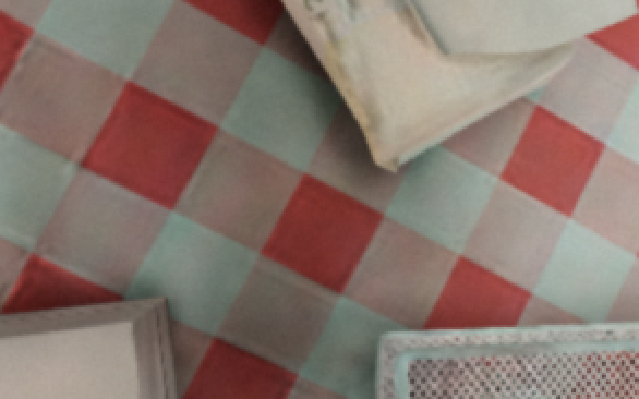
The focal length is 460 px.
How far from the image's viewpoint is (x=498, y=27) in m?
0.165

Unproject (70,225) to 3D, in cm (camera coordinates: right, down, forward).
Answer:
(-9.8, 1.2, 21.4)

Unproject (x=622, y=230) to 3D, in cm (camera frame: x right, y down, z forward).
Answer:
(15.1, 1.5, 20.5)

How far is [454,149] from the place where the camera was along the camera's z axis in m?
0.210

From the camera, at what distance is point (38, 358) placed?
17.7 cm

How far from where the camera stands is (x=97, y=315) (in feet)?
0.634

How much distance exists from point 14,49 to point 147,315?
12.2cm

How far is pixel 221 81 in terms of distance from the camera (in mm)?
215

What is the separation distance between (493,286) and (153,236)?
0.153 meters

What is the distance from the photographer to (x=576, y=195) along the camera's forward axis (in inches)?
8.15

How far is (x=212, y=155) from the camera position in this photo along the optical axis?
0.213m

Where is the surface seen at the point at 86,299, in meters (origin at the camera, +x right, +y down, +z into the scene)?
(-0.093, 0.043, 0.212)

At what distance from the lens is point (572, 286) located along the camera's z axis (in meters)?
0.205

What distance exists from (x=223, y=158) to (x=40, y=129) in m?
0.072

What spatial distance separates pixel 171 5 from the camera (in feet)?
0.712
